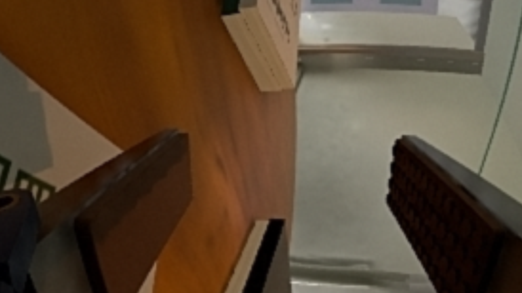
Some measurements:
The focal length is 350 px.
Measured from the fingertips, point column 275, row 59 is twenty-seven centimetres away.
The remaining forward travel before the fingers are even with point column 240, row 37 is twenty-four centimetres.
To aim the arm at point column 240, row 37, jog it five centimetres left and five centimetres up.
